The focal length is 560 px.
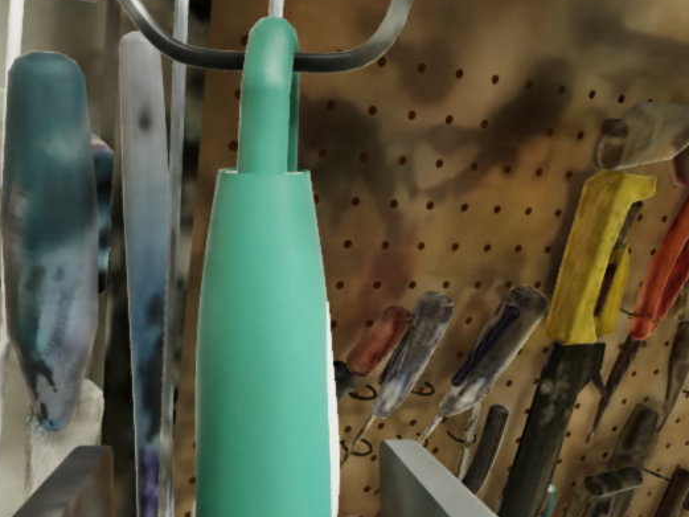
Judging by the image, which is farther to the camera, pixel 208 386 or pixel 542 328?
pixel 542 328

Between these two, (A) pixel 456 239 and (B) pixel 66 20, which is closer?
(B) pixel 66 20

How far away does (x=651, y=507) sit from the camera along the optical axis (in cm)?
58.2

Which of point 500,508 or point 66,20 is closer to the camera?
point 66,20

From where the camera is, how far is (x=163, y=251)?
4.43 inches

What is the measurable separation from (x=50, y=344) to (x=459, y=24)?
0.276 meters

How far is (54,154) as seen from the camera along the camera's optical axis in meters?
0.106

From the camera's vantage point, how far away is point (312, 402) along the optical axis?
0.072 metres

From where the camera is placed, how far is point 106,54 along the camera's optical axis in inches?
9.57

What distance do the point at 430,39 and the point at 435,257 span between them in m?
0.129

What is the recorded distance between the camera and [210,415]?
0.069 meters

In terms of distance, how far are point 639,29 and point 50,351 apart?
15.36 inches

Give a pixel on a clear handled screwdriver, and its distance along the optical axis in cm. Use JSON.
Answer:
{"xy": [474, 386], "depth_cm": 30.9}

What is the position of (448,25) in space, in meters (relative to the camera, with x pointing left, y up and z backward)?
(-0.053, 0.126, -0.311)

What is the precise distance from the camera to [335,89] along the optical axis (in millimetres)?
292

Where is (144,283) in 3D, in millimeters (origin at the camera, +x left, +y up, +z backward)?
(43, -5, -112)

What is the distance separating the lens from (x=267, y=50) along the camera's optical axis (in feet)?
0.209

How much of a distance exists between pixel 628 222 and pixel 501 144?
8.6 centimetres
